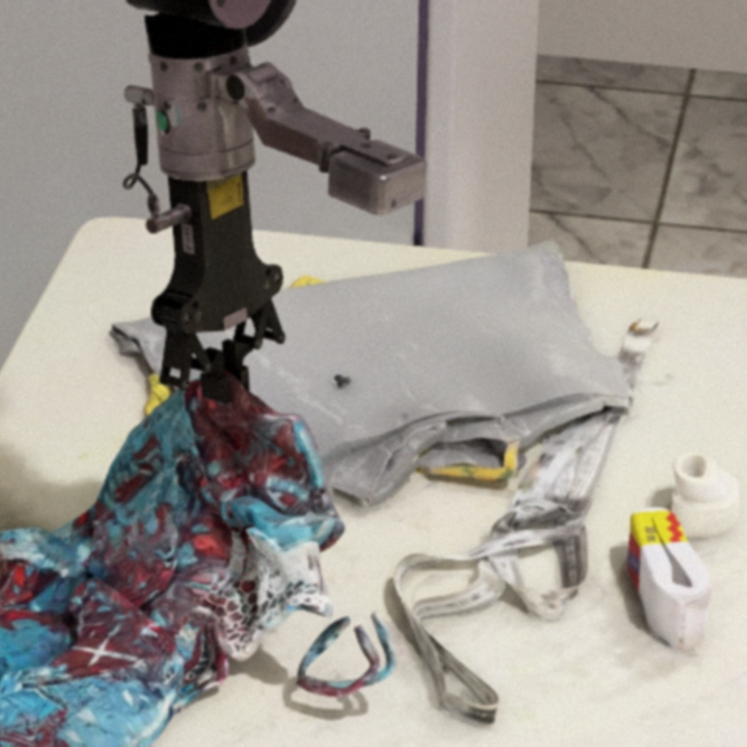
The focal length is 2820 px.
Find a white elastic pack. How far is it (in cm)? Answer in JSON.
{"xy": [682, 585], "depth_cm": 174.8}
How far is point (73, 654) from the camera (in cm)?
172.2
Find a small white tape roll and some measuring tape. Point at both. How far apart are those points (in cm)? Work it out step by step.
Small white tape roll: at (708, 484), depth ≈ 184.1 cm
Measuring tape: at (553, 495), depth ≈ 189.7 cm
Offset in the image plane ≈ 9.6 cm
Depth offset = 189.7 - 184.1 = 5.6 cm
Distance = √(offset in the image plane² + depth offset²) = √(9.6² + 5.6²) = 11.1 cm
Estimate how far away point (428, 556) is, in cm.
182.4
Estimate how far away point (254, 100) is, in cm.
159.8
